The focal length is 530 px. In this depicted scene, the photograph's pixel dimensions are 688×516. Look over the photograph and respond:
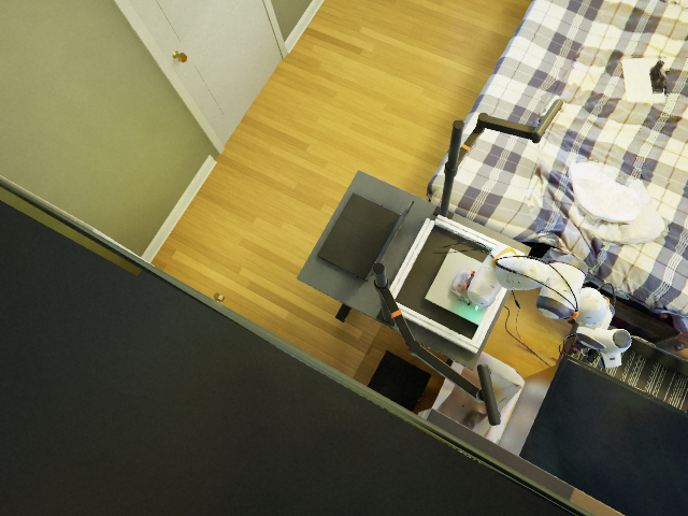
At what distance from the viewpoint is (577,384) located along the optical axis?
1.937m

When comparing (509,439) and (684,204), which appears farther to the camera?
(684,204)

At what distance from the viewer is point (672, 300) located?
2.541 metres

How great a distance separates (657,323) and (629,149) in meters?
0.912

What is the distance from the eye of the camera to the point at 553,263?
1759mm

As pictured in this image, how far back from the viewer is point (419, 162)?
357.6 centimetres

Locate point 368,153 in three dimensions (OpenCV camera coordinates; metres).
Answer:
(0.165, -0.717, 3.641)

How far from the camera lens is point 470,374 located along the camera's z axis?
10.051 ft

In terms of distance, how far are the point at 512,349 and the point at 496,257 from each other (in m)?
1.362

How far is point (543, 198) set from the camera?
275.6 centimetres

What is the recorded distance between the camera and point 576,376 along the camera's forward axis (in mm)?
1945

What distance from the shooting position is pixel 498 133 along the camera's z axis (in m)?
2.890

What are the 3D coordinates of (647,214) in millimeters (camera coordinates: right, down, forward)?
(1479, -212, 2593)

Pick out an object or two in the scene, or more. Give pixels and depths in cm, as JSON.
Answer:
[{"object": "paper", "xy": [640, 69], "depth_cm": 289.9}, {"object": "open laptop computer", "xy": [348, 249], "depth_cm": 249.5}]

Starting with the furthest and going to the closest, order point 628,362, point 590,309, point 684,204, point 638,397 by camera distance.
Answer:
point 684,204 → point 628,362 → point 638,397 → point 590,309

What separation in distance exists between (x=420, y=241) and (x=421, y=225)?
4.23 inches

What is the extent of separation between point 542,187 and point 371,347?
134.4 cm

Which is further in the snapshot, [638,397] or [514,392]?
[514,392]
